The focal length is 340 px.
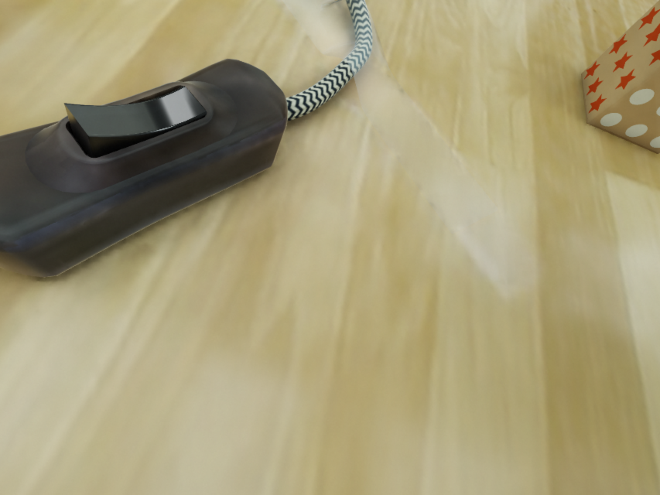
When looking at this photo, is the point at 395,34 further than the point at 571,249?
Yes

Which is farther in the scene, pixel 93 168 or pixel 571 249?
pixel 571 249

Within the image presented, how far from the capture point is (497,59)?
0.130m

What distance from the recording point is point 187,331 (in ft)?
0.209

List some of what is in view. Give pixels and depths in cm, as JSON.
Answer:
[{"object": "black switch", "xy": [42, 230], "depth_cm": 4.9}, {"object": "lamp cord", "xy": [333, 78], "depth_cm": 9.4}]

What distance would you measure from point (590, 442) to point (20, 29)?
164 mm

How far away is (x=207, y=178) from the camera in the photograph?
68 millimetres

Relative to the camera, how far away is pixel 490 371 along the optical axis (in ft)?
0.251

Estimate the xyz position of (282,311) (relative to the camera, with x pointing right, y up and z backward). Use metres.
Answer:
(-0.010, -0.013, -0.070)

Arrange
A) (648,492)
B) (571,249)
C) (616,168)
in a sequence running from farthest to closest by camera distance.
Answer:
(616,168) → (571,249) → (648,492)

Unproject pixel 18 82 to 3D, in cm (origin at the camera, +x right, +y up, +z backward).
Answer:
(-7.2, 3.8, -7.6)

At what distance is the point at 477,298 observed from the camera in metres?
0.083

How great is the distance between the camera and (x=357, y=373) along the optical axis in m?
0.069

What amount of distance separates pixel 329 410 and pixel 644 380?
79 mm

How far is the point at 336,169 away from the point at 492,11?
0.115 meters

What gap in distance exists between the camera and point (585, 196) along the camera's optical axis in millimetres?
109

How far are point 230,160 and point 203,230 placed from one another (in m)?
0.017

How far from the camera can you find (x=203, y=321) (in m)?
0.065
